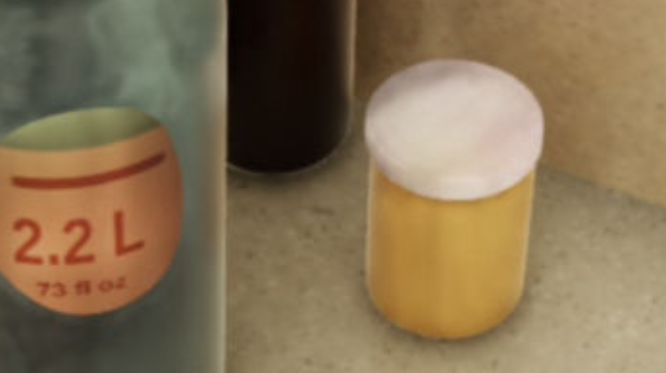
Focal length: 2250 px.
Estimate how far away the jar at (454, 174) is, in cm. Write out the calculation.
Physical size ≈ 11.4 cm
Opposite edges: (454, 60), (454, 337)
Size in the image = 337 - 60 = 277 px
Distance from the camera = focal length * physical size / size in the image = 2250 * 11.4 / 277 = 92.6 cm
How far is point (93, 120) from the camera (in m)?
0.711
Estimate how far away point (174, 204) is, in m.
0.759
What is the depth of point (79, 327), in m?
0.774
